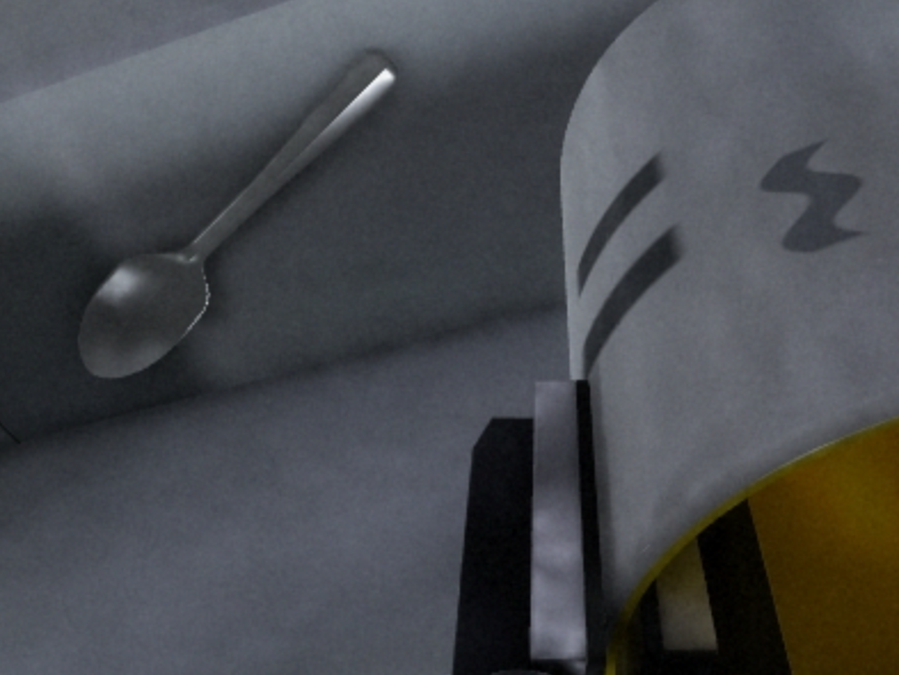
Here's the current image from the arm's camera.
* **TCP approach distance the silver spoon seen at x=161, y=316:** 0.15 m
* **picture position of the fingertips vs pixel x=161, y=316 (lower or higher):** lower
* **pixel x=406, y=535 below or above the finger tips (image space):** below
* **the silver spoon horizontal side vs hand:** left
